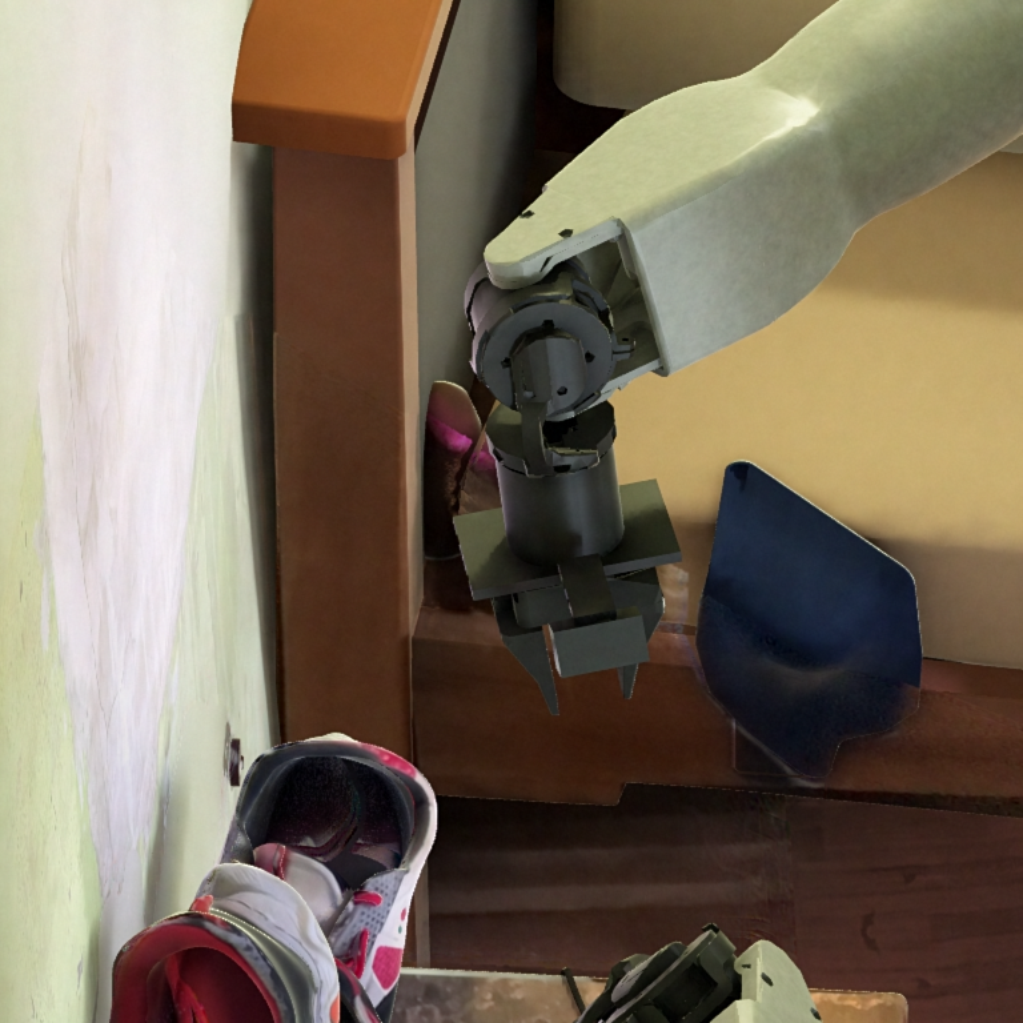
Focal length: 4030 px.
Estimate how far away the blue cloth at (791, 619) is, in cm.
271.1
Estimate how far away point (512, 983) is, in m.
2.283
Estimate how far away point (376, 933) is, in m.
2.191
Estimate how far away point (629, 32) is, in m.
3.001
